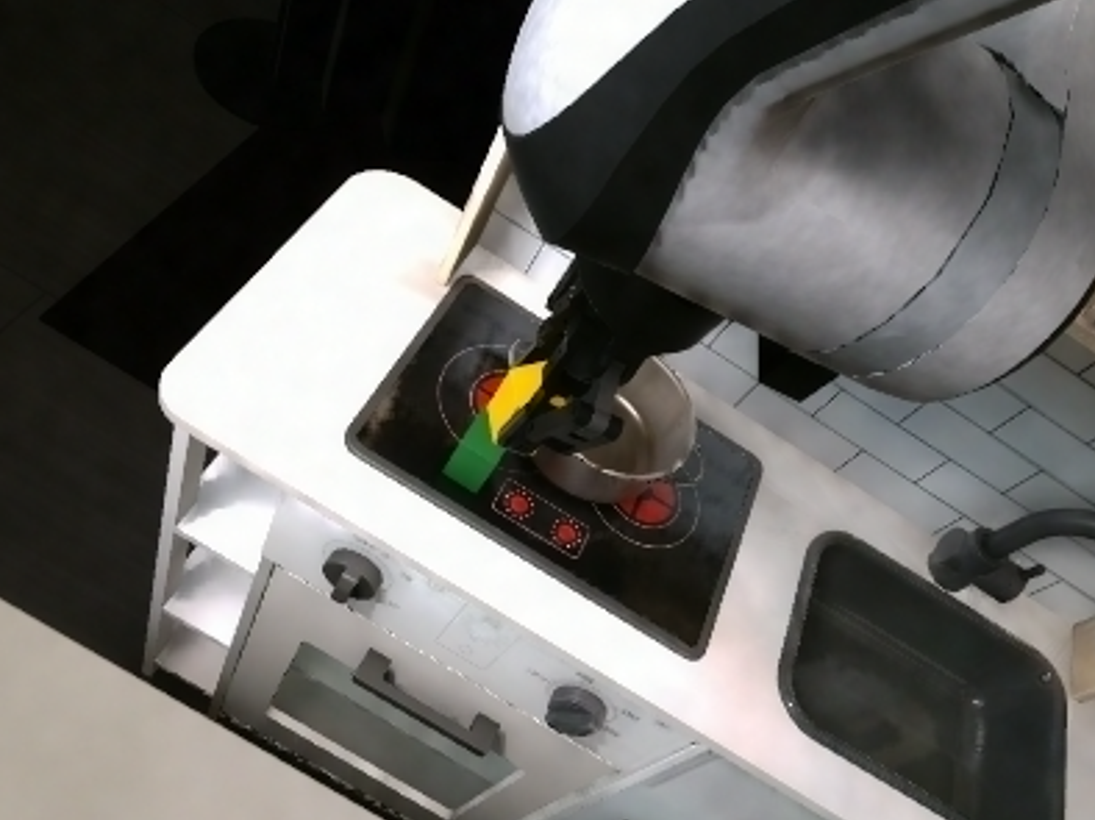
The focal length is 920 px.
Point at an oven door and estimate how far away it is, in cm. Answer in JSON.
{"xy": [359, 738], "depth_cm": 89.3}
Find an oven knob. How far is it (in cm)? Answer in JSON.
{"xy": [562, 715], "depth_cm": 62.8}
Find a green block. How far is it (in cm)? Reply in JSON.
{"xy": [473, 446], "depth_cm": 57.3}
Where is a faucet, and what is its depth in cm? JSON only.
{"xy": [990, 576], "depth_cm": 70.6}
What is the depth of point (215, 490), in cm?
74.4
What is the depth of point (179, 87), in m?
1.451
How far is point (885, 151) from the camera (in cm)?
22.1
